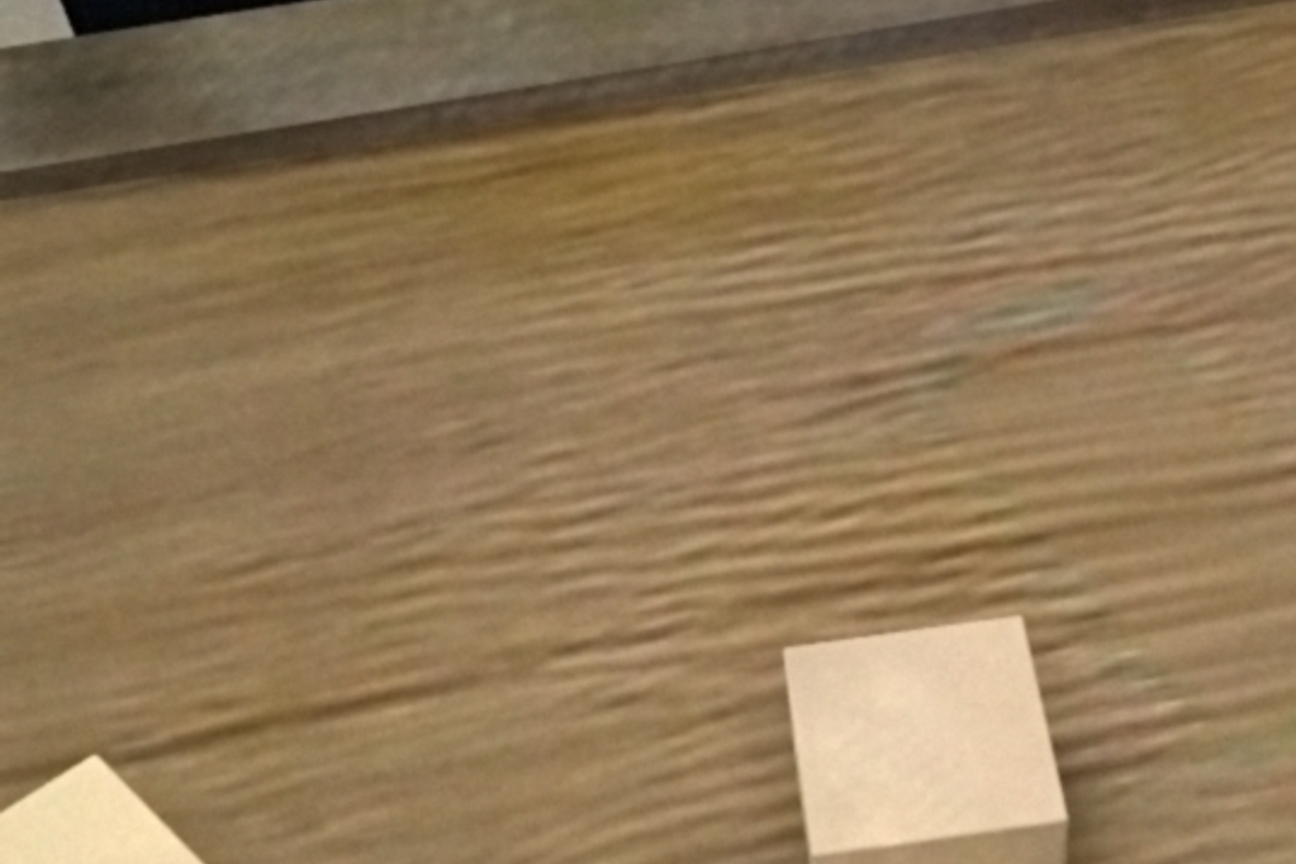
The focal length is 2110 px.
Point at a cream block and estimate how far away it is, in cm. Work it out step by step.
Pixel: (942, 814)
Edges: (803, 817), (1059, 782)
Span in the image = sqrt((1059 - 803)^2 + (817 - 782)^2) = 258 px
Physical span: about 2.9 cm
Distance from the camera = focal length * physical span / span in the image = 2110 * 2.9 / 258 = 23.7 cm
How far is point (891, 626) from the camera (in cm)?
29.1
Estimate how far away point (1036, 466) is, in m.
0.308
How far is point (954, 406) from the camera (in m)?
0.316
